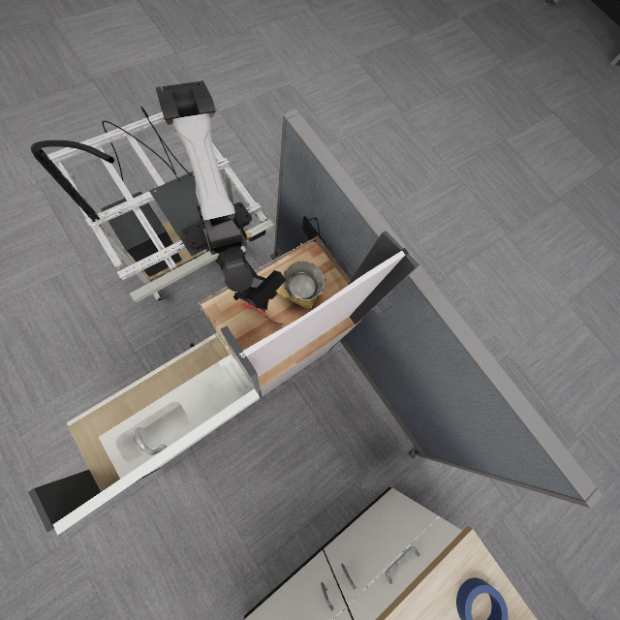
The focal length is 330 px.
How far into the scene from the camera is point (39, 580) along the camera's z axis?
1.160 metres

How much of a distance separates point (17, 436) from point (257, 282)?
1292 millimetres

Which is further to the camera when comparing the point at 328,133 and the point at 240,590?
the point at 328,133

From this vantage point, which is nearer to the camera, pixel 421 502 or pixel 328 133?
pixel 421 502

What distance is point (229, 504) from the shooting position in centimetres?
130.7

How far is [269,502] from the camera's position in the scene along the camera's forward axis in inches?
52.29

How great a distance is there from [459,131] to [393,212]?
804 mm

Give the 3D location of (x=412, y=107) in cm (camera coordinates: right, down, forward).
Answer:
(65.2, -129.6, 207.9)

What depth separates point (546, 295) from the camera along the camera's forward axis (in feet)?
5.902

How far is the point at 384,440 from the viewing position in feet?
4.788

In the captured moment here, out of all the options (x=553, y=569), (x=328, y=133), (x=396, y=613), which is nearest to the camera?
(x=396, y=613)

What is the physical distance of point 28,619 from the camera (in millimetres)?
1126

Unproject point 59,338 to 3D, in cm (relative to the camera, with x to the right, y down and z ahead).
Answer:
(-107.8, 12.3, 140.1)

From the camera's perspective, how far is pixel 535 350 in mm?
1692

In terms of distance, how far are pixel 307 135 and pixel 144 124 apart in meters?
0.595

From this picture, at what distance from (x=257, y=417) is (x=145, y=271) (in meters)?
0.785

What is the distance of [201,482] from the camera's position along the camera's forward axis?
1.315m
